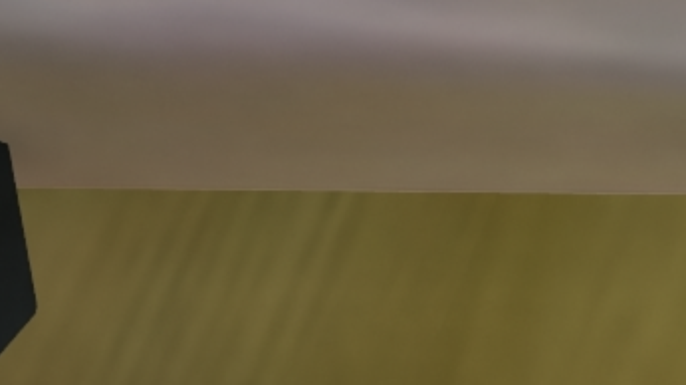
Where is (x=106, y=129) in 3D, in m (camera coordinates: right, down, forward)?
(-0.021, -0.006, 0.091)

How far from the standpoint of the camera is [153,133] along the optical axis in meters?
0.093

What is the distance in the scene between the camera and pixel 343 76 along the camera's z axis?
0.072 m

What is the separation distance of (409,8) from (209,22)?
0.012 m

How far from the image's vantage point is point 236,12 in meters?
0.057

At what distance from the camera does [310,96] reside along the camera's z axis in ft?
0.256

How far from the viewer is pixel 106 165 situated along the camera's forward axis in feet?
0.364

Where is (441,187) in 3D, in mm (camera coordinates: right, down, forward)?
(13, -1, 130)

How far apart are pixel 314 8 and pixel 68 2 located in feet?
0.044

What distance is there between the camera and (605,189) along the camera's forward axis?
0.439 feet

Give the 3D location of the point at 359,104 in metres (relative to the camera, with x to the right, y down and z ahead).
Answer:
(0.001, -0.007, 0.081)

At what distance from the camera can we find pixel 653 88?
75 mm

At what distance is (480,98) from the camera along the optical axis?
0.079 m

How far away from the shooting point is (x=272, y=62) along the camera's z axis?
68 millimetres
